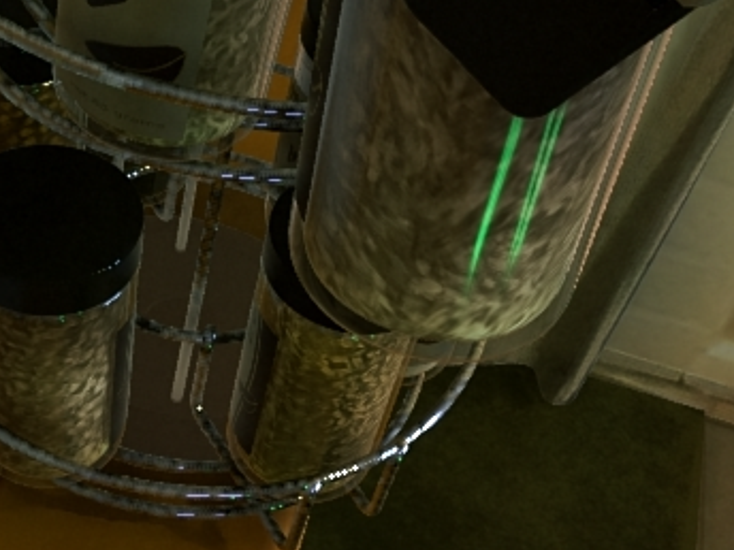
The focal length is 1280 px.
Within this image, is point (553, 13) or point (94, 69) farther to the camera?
point (94, 69)

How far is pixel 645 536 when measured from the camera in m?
1.469

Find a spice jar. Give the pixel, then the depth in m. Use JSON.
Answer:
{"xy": [11, 376], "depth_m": 0.304}

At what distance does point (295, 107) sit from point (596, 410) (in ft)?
4.582

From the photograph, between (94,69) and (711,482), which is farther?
(711,482)

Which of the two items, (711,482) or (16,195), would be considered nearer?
(16,195)

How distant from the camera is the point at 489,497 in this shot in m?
1.456

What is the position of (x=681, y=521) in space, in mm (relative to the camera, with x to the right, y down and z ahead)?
(362, 284, 1494)

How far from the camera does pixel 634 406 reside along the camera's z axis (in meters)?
1.597

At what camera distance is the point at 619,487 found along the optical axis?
1507mm

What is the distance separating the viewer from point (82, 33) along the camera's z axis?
0.232 m

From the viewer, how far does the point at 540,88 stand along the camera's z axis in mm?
137

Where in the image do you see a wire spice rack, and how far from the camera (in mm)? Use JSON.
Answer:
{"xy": [216, 282], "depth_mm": 418}

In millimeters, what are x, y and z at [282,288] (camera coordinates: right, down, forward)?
(-20, 3, 301)

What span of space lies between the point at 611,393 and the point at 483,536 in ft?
0.948

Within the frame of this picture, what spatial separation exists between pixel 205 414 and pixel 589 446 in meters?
1.218

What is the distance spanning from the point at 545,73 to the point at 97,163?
7.40 inches

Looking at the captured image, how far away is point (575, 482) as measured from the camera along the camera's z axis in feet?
4.911

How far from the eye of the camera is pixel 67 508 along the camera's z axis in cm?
36.1
